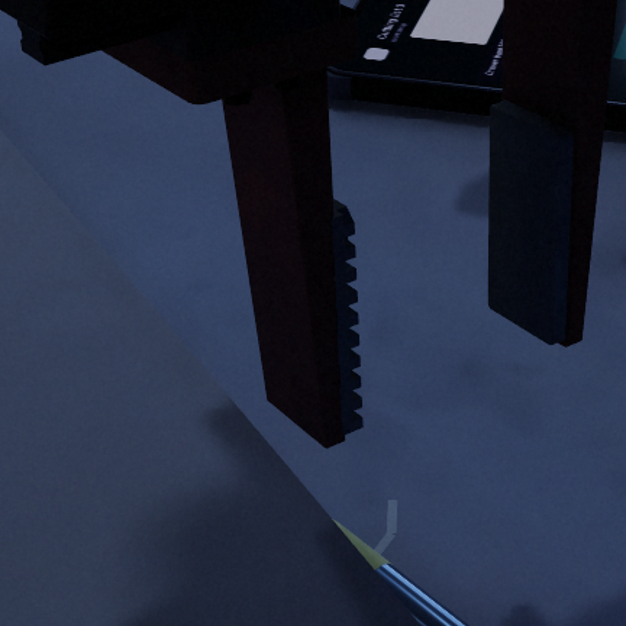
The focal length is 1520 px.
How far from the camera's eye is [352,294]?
0.240 metres

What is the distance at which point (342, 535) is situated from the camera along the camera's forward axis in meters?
0.260

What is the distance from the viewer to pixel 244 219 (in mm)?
244

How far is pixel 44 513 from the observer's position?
270 mm

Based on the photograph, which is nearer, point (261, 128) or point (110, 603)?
point (261, 128)

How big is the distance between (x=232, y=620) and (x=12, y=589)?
0.129ft

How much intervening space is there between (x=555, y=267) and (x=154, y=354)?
0.085 metres

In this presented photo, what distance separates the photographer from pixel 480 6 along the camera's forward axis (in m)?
0.474

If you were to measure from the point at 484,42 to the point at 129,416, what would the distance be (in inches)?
8.37

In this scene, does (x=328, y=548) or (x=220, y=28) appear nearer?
(x=220, y=28)

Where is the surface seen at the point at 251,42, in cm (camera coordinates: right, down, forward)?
(-0.8, -3.5, 19.9)

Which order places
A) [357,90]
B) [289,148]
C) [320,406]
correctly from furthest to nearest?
[357,90]
[320,406]
[289,148]

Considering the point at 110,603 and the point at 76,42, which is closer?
the point at 76,42

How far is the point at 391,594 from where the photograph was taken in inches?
9.76

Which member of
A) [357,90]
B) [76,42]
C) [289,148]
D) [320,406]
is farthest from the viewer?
[357,90]

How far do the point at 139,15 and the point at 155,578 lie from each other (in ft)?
0.351

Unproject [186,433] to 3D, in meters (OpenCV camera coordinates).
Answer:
(-0.024, 0.023, 0.284)

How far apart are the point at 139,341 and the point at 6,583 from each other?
0.223 feet

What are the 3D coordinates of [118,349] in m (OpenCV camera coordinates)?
(-0.039, 0.007, 0.307)

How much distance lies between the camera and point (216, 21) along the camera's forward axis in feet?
0.640

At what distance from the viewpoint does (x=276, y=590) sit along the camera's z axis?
0.822ft

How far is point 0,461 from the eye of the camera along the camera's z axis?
28.2 centimetres

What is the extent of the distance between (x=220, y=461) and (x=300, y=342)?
4.3 cm
